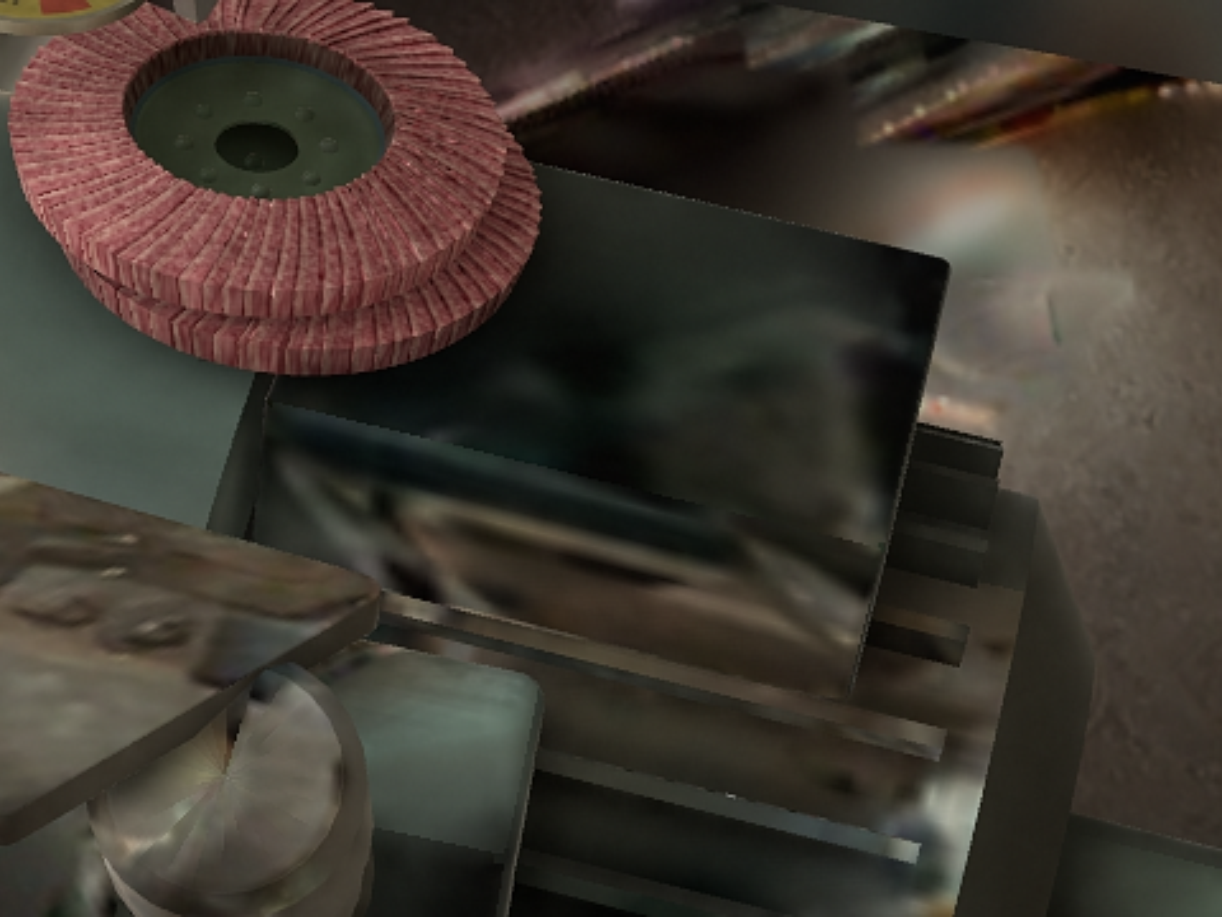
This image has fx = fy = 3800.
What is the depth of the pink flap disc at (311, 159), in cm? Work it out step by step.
True span ~ 10.0 cm
Edges: (15, 159), (503, 159)
Span in pixels = 503 - 15 = 488 px
Depth = focal length * true span / span in pixels = 3800 * 10.0 / 488 = 77.9 cm
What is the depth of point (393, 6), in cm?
125.1
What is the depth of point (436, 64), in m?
0.803
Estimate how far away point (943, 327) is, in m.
1.159
